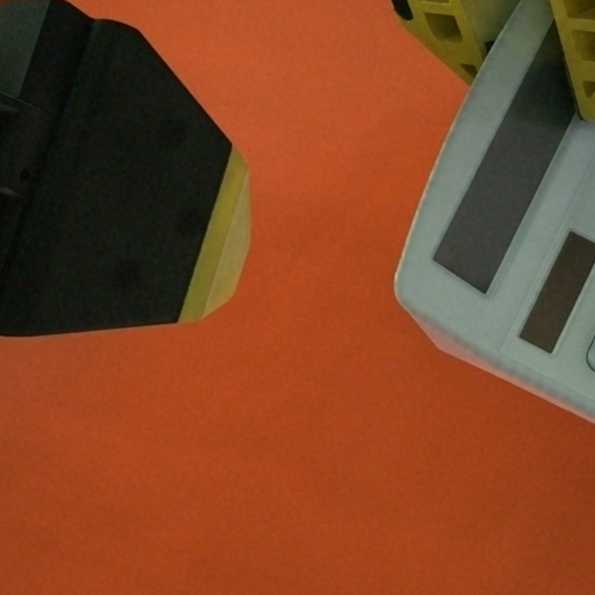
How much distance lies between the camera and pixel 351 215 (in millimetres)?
570

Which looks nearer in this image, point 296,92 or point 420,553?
point 420,553

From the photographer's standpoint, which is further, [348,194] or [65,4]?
[348,194]

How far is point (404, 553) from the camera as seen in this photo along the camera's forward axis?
20.58 inches

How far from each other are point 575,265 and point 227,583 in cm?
16.9

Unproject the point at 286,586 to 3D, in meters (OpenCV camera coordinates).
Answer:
(-0.003, 0.094, 0.521)

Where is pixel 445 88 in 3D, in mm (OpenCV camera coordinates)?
(53, -75, 580)

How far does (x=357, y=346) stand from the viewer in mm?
552

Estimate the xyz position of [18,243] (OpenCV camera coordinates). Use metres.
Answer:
(-0.050, -0.010, 0.289)

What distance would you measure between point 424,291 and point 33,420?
19.0cm

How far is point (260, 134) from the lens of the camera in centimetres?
58.9

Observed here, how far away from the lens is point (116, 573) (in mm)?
526

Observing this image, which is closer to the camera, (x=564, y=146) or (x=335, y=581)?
(x=564, y=146)

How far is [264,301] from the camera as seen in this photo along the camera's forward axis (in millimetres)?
562

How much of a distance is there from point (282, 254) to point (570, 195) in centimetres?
15.7

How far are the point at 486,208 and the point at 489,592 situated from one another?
149 millimetres

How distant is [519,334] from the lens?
0.42 m

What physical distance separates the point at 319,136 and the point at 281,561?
157 mm

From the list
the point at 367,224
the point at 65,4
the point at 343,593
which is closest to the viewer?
the point at 65,4

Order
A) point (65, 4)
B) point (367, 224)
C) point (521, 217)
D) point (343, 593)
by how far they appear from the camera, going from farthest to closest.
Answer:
point (367, 224), point (343, 593), point (521, 217), point (65, 4)

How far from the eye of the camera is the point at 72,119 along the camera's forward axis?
0.29 metres

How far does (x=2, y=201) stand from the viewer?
0.29 metres

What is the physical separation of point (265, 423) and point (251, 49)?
0.487 ft
